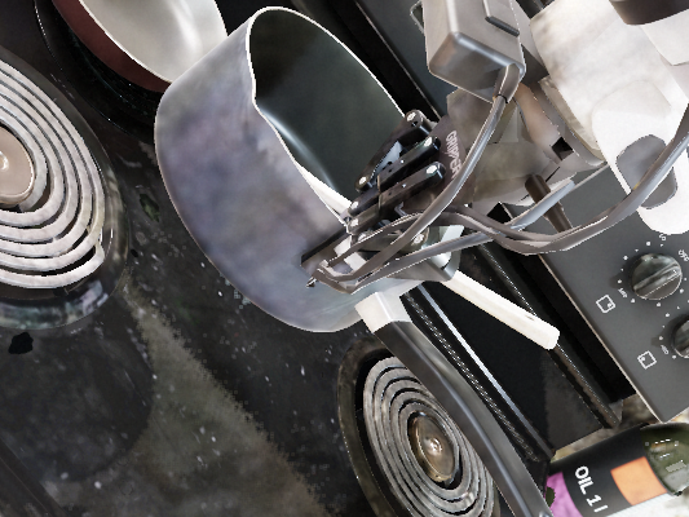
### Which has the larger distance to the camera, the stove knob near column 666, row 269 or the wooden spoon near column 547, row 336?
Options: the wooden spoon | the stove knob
the stove knob

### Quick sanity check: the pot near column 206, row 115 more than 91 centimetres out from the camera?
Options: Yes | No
No

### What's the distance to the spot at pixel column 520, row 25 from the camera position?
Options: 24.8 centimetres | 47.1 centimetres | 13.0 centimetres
47.1 centimetres

